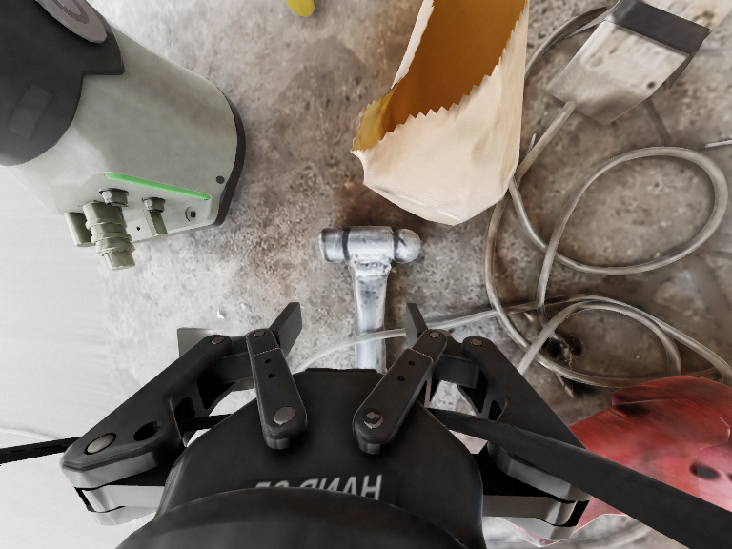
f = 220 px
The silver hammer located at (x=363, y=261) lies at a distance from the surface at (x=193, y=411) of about 5.8 inches.
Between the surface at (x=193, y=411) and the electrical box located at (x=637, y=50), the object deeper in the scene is the electrical box located at (x=637, y=50).
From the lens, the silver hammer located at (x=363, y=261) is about 8.0 inches away.
